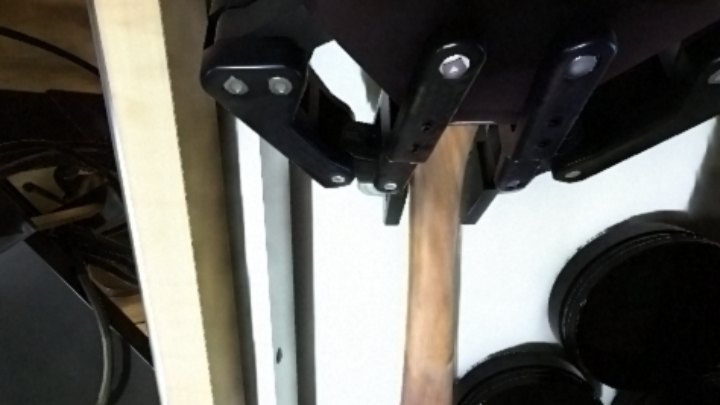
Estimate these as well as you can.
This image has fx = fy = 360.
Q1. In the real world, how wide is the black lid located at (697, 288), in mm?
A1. Close to 94 mm.

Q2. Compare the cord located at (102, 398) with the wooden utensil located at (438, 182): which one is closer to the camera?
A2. Closer: the wooden utensil

